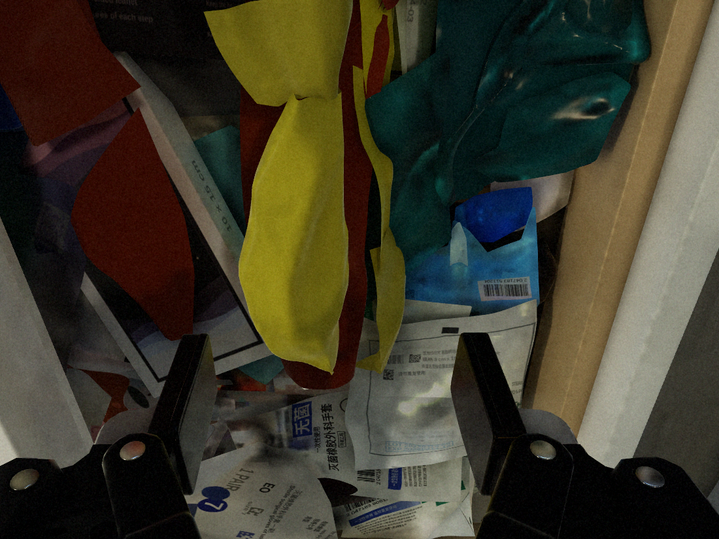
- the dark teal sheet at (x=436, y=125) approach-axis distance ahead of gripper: 12.9 cm
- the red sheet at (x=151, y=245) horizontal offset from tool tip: left: 8.8 cm
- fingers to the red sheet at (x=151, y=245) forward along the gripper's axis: 11.2 cm
